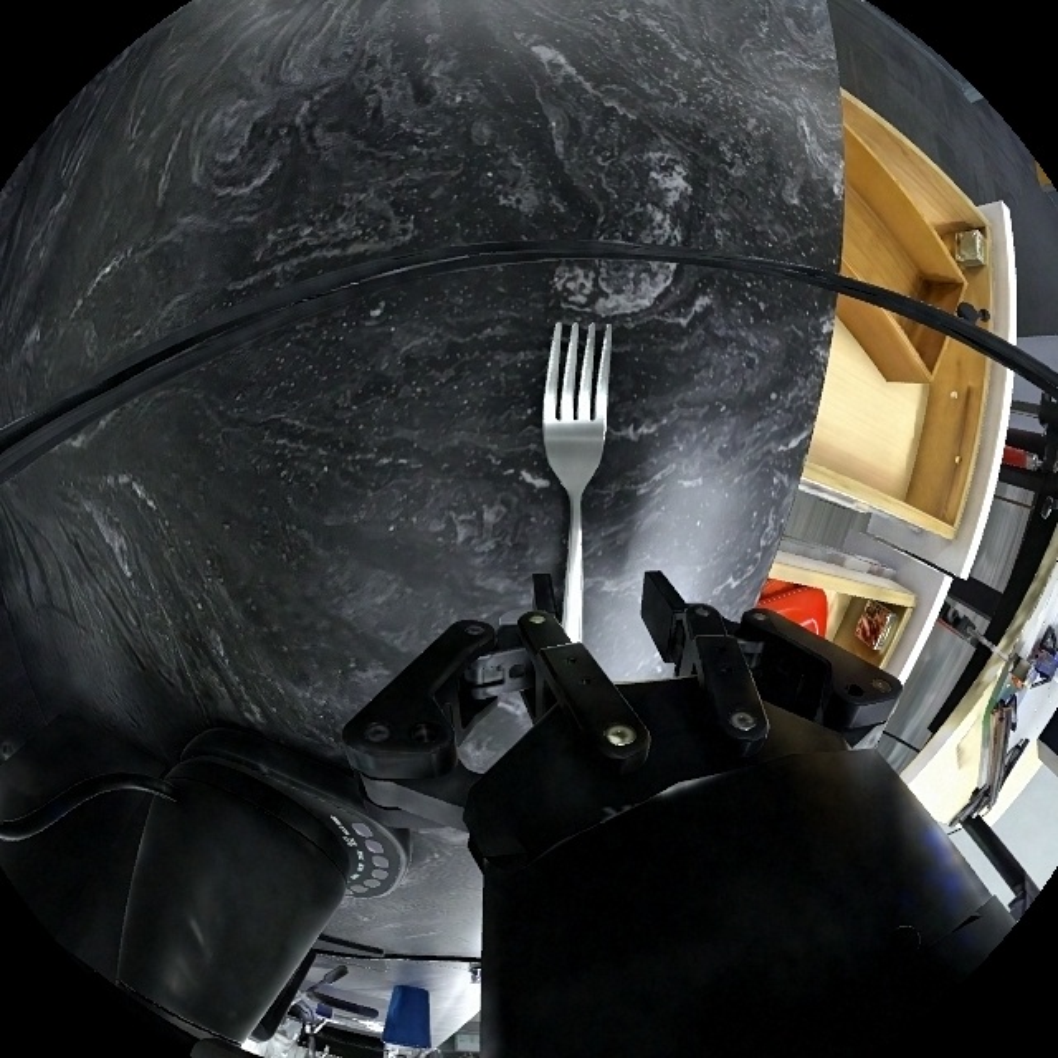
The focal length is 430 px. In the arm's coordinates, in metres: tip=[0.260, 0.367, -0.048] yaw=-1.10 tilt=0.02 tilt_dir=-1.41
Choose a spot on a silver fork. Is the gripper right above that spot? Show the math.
Silver fork: pixel (571, 447)
Going straight down, the gripper lands at: (588, 574)
Gap right in the image ~ -0.010 m
Gap up in the image ~ 0.058 m
Image right, in the arm's axes = (cos(yaw), sin(yaw)) = (cos(-1.10), sin(-1.10)) = (0.454, -0.891)
Image up, in the arm's axes = (-sin(yaw), cos(yaw)) = (0.891, 0.454)
Move = gap right * image right + gap up * image up = -0.010 * (0.454, -0.891) + 0.058 * (0.891, 0.454) = (0.047, 0.035) m
Goal = tip + move = (0.260, 0.367) + (0.047, 0.035) = (0.307, 0.402) m
Distance to move = sqrt(0.047**2 + 0.035**2) = 0.059 m
Lined up (within 0.02 m)? 0.059 >= 0.02, so no
